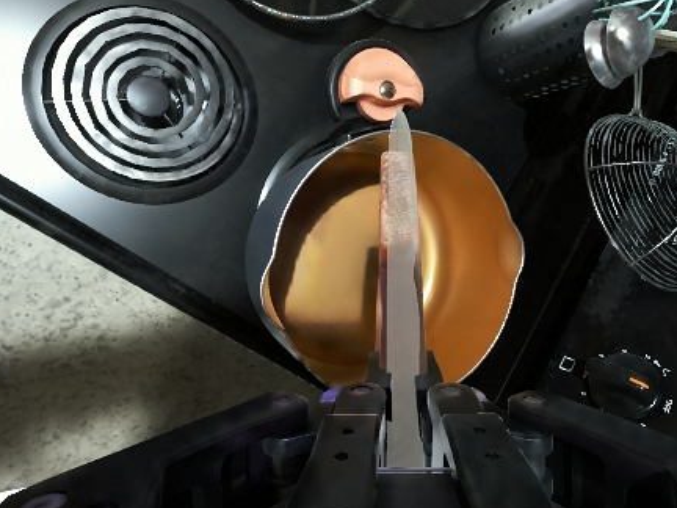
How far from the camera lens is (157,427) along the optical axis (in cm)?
49.3

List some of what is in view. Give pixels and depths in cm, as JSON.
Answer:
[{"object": "steel utensil", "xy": [608, 60], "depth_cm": 36.8}, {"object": "steel skimmer", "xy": [637, 105], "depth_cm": 38.6}, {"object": "teal whisk", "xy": [668, 2], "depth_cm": 33.5}]

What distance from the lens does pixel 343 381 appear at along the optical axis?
0.410m

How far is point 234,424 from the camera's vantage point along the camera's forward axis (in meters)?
0.101

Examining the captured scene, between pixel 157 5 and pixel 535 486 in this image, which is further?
pixel 157 5

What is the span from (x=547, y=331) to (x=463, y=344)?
11.6 cm

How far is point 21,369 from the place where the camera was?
451mm

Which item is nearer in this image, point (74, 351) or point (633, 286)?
point (633, 286)

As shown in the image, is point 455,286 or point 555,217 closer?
point 455,286

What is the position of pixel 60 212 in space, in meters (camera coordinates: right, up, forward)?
(-0.230, 0.035, 0.415)

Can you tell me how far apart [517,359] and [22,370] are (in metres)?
0.467

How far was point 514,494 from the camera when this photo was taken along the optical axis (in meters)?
0.065

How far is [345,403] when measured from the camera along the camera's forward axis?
0.353 feet

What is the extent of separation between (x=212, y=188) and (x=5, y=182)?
0.155 metres

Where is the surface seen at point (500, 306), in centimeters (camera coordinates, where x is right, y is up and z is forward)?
(15.1, -4.9, 42.2)

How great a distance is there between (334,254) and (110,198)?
0.207 meters

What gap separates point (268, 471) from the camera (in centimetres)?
11.5

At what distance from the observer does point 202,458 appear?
93 millimetres
